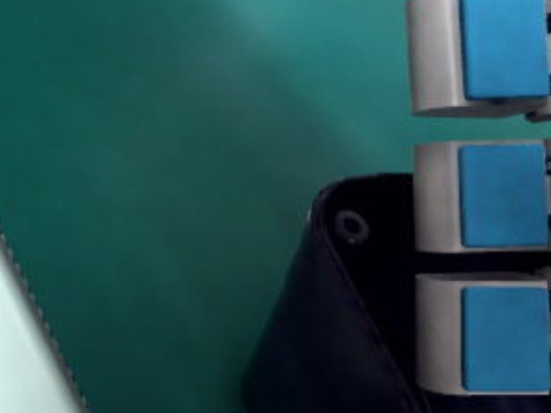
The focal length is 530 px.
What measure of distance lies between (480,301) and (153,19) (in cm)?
23.7

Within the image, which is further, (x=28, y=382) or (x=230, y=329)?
(x=230, y=329)

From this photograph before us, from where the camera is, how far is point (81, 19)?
0.262 meters

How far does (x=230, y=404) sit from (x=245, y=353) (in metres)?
0.018

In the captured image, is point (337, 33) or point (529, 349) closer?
point (529, 349)

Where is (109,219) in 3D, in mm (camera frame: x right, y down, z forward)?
(-62, 5, 199)

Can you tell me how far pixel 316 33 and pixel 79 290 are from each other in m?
0.231

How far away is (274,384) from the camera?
148 mm

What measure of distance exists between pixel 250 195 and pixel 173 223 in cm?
3.9

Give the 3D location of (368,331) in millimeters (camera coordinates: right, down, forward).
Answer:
(18, 25, 105)

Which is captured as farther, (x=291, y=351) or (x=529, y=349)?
(x=291, y=351)

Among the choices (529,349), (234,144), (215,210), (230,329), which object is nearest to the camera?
(529,349)

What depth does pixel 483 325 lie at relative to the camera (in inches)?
4.41

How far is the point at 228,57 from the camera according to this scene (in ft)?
0.942

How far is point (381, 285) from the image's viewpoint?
7.46 inches

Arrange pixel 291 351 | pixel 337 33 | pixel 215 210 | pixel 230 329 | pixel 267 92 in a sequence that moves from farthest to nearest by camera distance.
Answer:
pixel 337 33 > pixel 267 92 > pixel 215 210 > pixel 230 329 > pixel 291 351

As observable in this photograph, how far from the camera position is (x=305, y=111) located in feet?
0.929

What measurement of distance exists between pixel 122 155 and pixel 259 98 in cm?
8.6

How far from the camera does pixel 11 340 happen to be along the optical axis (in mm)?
134

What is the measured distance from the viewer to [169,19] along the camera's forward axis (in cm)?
28.9

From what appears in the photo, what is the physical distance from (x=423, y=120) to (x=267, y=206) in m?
0.140

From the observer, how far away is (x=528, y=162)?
0.367 ft

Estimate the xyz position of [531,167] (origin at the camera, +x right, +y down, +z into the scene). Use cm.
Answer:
(5.5, -0.8, 11.2)
